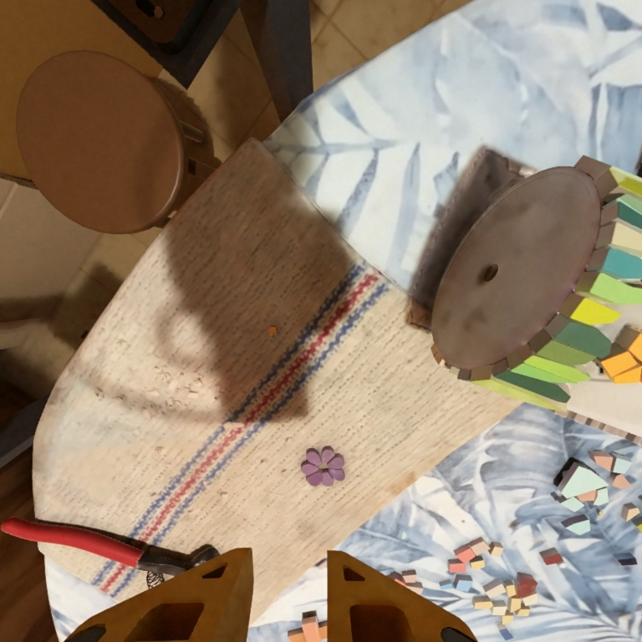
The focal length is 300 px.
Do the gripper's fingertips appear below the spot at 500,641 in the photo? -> no
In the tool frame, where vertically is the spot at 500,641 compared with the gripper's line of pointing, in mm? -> down by 300
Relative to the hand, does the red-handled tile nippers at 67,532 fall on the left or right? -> left
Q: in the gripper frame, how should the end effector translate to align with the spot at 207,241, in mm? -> left by 66, then up by 103
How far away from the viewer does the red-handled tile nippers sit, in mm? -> 255
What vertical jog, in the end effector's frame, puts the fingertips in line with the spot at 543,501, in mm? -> down by 115
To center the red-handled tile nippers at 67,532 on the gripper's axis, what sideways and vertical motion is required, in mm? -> left by 209, then down by 137
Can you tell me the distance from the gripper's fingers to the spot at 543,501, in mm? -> 285
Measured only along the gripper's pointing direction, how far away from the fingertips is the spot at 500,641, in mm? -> 191
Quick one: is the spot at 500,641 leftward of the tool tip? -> no
